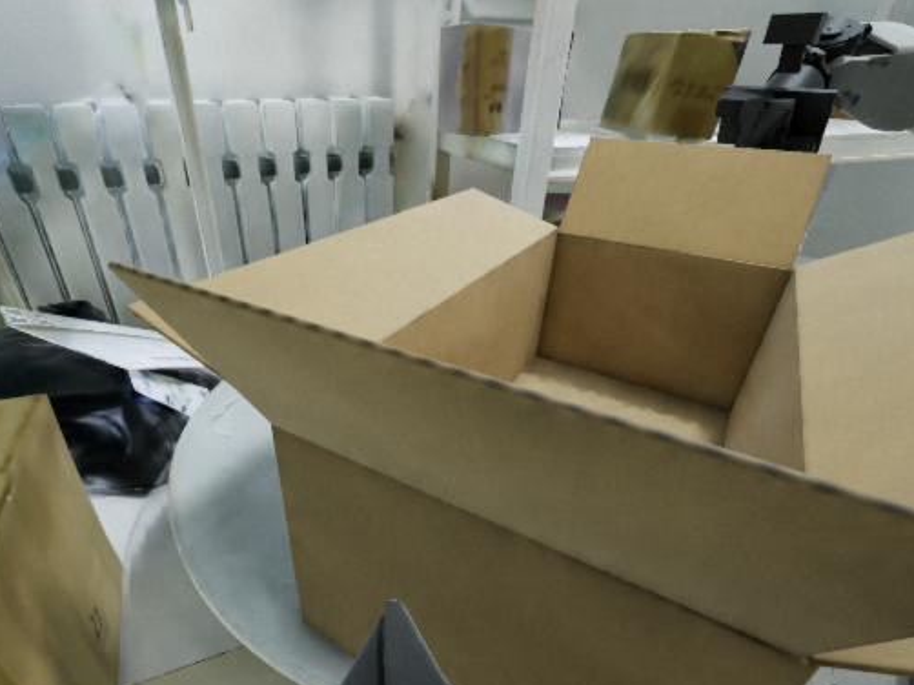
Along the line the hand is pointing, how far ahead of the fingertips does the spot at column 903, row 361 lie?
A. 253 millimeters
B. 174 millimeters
B
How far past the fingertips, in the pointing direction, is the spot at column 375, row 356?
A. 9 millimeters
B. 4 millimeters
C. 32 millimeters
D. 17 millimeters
C
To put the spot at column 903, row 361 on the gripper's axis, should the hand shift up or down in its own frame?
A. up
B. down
A
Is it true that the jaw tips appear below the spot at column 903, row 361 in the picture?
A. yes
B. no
A
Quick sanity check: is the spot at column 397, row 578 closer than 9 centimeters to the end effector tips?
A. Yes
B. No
B
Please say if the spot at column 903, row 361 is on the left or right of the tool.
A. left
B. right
B
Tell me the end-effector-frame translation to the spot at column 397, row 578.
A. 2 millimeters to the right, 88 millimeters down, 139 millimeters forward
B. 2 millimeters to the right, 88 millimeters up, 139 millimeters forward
A
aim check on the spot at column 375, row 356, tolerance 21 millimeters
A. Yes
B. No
B
